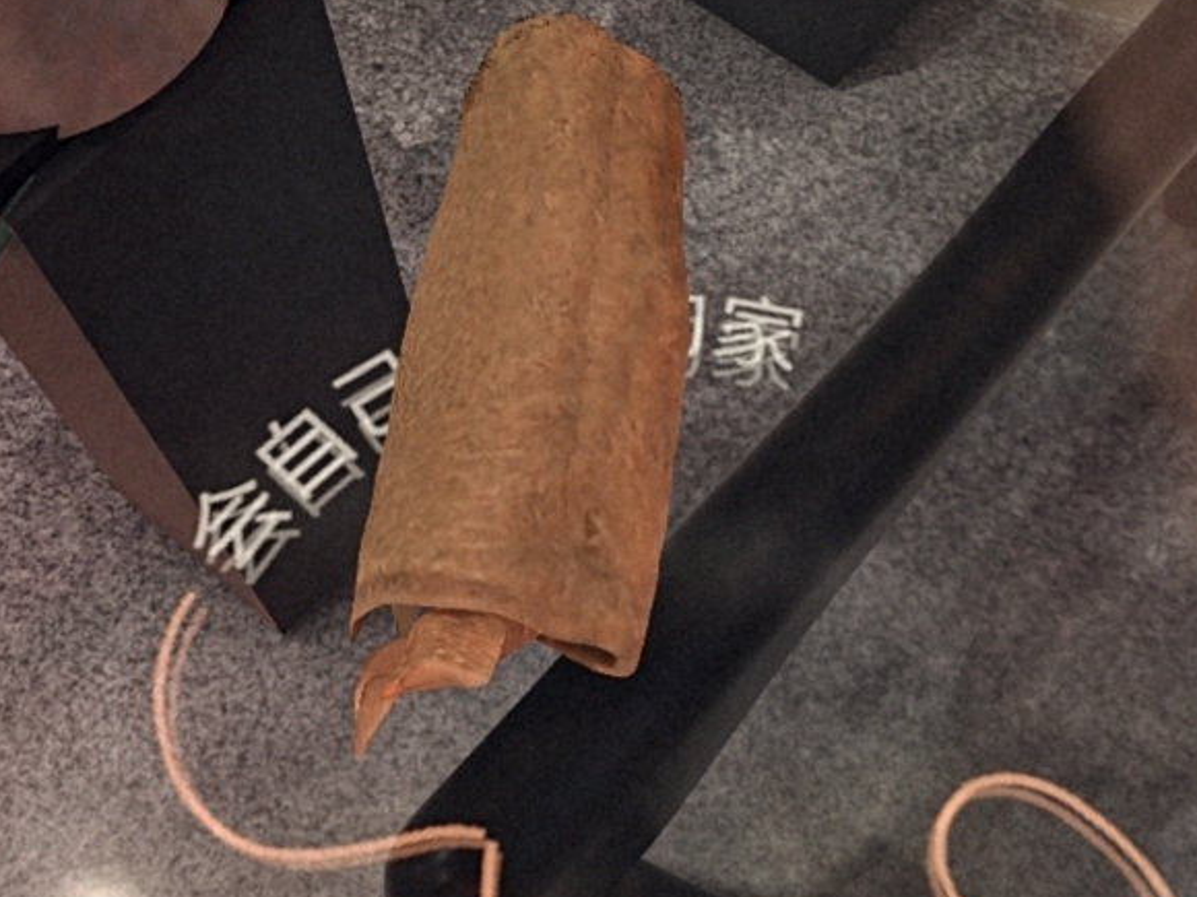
the brown rolled cylinder at (591, 283) width (cm): 7.9
range to the brown rolled cylinder at (591, 283) (cm): 38.8
